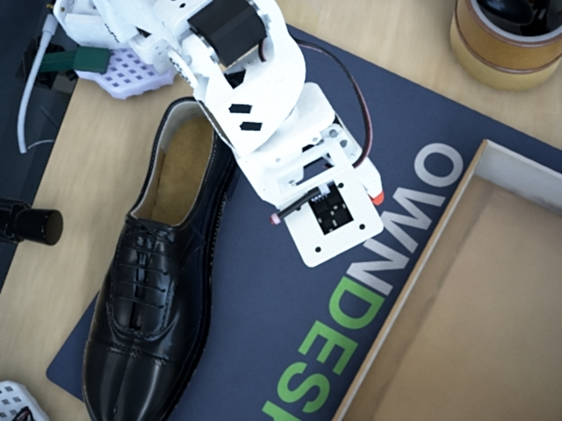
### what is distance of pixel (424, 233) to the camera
~66.9 cm

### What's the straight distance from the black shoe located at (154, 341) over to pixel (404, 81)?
~31.4 cm

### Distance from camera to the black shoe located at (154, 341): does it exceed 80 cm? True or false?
False

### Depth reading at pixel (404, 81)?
~71.2 cm

